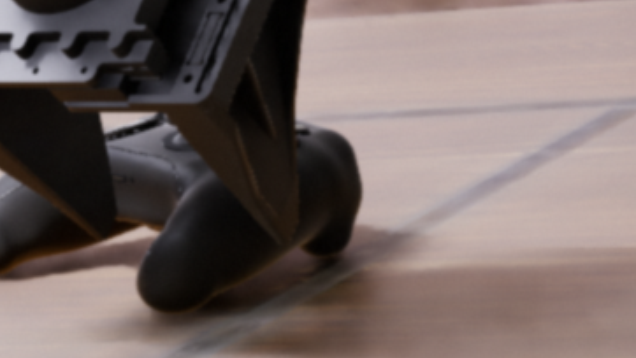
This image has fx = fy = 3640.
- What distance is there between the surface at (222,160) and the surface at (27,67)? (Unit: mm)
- approximately 68 millimeters
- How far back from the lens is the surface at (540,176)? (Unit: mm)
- approximately 1345 millimeters
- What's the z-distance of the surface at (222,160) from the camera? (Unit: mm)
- approximately 1139 millimeters
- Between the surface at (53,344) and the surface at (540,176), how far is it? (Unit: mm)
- approximately 237 millimeters
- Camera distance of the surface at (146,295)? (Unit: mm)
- approximately 1201 millimeters
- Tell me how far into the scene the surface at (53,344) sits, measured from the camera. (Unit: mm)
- approximately 1188 millimeters
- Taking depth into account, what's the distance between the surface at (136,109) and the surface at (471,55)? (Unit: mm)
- approximately 530 millimeters
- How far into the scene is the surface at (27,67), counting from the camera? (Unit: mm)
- approximately 1143 millimeters
